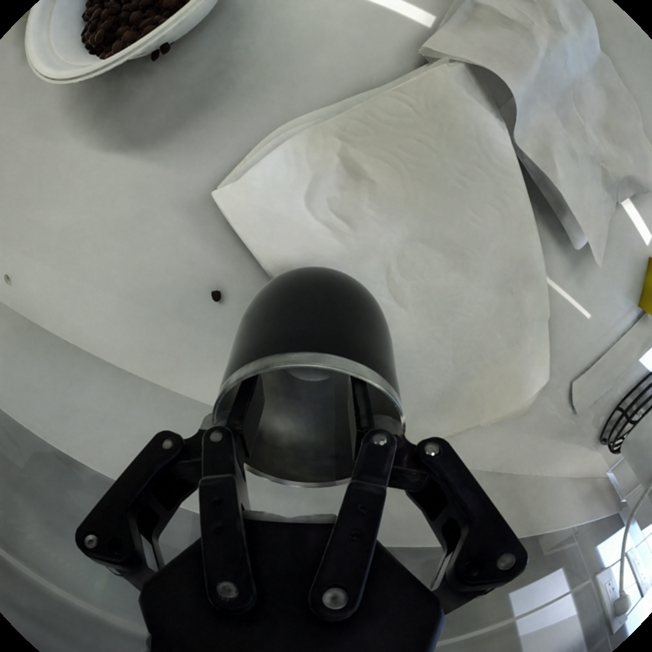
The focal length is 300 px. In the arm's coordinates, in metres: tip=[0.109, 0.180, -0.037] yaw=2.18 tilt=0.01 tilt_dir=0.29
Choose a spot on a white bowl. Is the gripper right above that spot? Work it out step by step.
White bowl: at (174, 32)
Going straight down, the gripper lands at: (307, 358)
Offset right in the image ≈ -0.073 m
Offset up in the image ≈ 0.190 m
Image right, in the arm's axes = (cos(yaw), sin(yaw)) = (cos(2.18), sin(2.18)) = (-0.572, 0.820)
Image up, in the arm's axes = (-sin(yaw), cos(yaw)) = (-0.820, -0.572)
Move = offset right × image right + offset up × image up = -0.073 × (-0.572, 0.820) + 0.190 × (-0.820, -0.572) = (-0.114, -0.169) m
Target = tip + move = (0.109, 0.180) + (-0.114, -0.169) = (-0.005, 0.011) m
Distance to move = √((-0.114)² + (-0.169)²) = 0.204 m
Lined up (within 0.02 m)? 0.204 ≥ 0.02, so no
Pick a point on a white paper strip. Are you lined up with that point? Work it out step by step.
White paper strip: at (596, 379)
Going straight down, the gripper lands at: (307, 358)
Offset right in the image ≈ 0.329 m
Offset up in the image ≈ -0.079 m
Image right, in the arm's axes = (cos(yaw), sin(yaw)) = (cos(2.18), sin(2.18)) = (-0.572, 0.820)
Image up, in the arm's axes = (-sin(yaw), cos(yaw)) = (-0.820, -0.572)
Move = offset right × image right + offset up × image up = 0.329 × (-0.572, 0.820) + (-0.079) × (-0.820, -0.572) = (-0.123, 0.315) m
Target = tip + move = (0.109, 0.180) + (-0.123, 0.315) = (-0.014, 0.495) m
Distance to move = √((-0.123)² + 0.315²) = 0.338 m
Lined up (within 0.02 m)? 0.338 ≥ 0.02, so no
